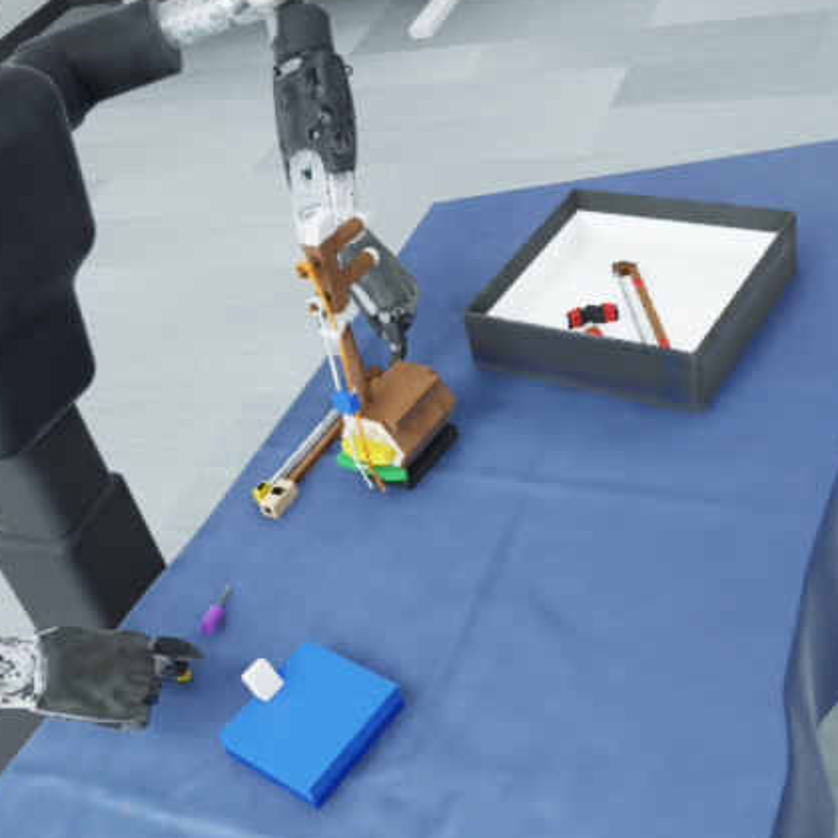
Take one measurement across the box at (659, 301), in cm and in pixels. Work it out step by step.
Physical size ≈ 28.6 cm
Endpoints: (487, 284), (766, 313)
Size in the image = sqrt((766 - 487)^2 + (313 - 284)^2) = 281 px
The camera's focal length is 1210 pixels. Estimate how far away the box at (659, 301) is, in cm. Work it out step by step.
Depth = focal length * physical size / size in the image = 1210 * 28.6 / 281 = 123.2 cm
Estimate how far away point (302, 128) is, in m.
1.28
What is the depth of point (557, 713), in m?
0.94
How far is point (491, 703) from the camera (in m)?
0.96
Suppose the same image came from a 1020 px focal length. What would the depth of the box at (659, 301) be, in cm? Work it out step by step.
Depth = focal length * physical size / size in the image = 1020 * 28.6 / 281 = 103.8 cm
